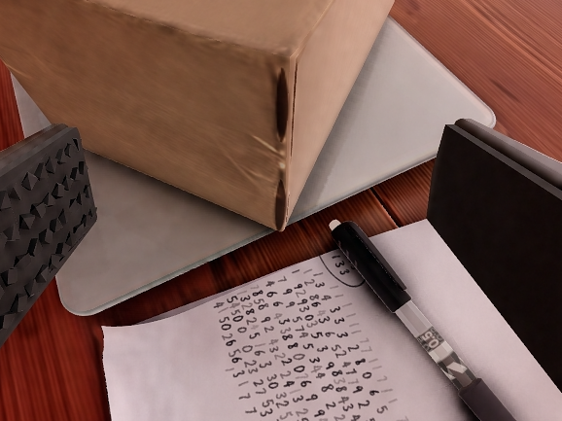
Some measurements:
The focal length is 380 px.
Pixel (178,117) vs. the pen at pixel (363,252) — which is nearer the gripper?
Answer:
Pixel (178,117) sits closer.
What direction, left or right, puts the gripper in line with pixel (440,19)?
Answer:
Should be right.
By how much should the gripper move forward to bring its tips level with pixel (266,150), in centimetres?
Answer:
Approximately 4.3 cm.
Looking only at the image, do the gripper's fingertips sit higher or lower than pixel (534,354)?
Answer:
The gripper's fingertips are higher in the image.
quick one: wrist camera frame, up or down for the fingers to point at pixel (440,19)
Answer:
That's a move up.
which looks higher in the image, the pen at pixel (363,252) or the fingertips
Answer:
In the image, the fingertips appear higher than the pen at pixel (363,252).
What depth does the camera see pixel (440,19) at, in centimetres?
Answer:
Depth: 30.9 cm.
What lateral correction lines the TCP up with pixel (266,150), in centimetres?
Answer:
From here, 0.3 cm to the right.
